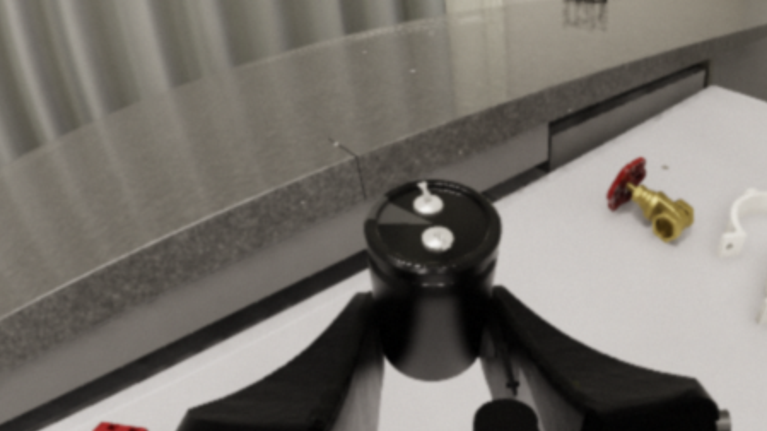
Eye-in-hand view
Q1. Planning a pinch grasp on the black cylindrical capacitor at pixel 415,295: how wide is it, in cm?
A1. 2.5 centimeters

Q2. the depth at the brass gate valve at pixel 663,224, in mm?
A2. 319 millimeters

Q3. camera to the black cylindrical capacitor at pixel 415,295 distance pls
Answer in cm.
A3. 8.2 centimeters

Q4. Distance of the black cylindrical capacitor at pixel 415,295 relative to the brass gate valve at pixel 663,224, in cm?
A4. 30.5 centimeters

